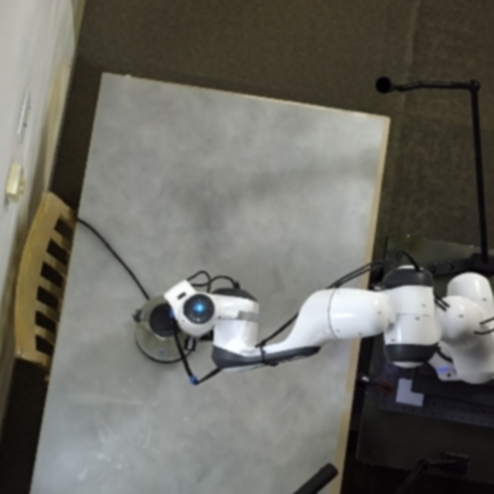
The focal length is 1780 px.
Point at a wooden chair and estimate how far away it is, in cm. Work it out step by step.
Location: (40, 235)
Edges: (27, 361), (56, 196)
Size in pixels = √((56 − 27)² + (361 − 196)²) = 168 px
Physical size ≈ 41.5 cm
Distance = focal length × physical size ÷ size in pixels = 1780 × 41.5 ÷ 168 = 439.7 cm
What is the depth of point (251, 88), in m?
5.362
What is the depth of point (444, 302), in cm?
384.8
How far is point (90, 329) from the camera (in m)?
4.468
